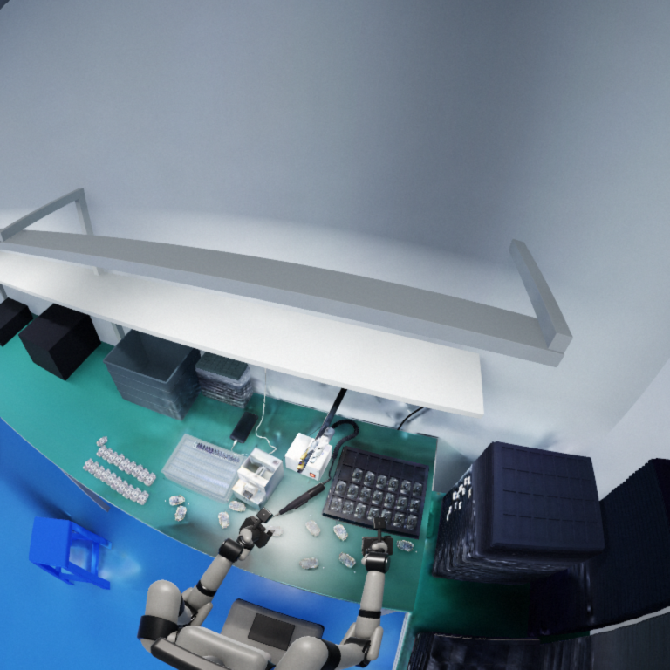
From where the picture was taken, the blue stool at (x=46, y=537) is about 1.07 metres away.
Measured from the camera, the black tray at (x=405, y=468) is 1.36 metres away.
The estimated depth of the clear tray at (x=203, y=473) from the camera is 1.24 metres.
Of the point at (x=364, y=392) and the point at (x=110, y=355), the one nearer the lens is the point at (x=364, y=392).
